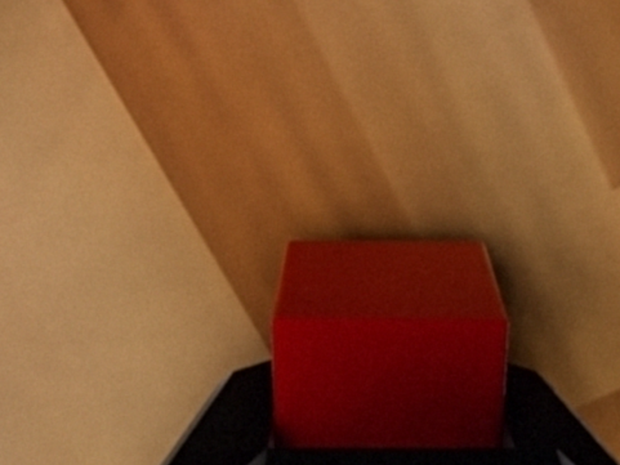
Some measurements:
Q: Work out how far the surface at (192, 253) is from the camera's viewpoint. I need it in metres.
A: ~0.170 metres.
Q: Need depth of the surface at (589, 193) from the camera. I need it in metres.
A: ~0.165 metres.
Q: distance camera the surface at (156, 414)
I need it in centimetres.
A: ~17.9 centimetres.
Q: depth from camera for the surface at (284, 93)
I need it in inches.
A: ~6.3 inches.
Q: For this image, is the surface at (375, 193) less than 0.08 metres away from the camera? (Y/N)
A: N.
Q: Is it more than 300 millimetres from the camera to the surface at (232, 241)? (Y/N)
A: N.
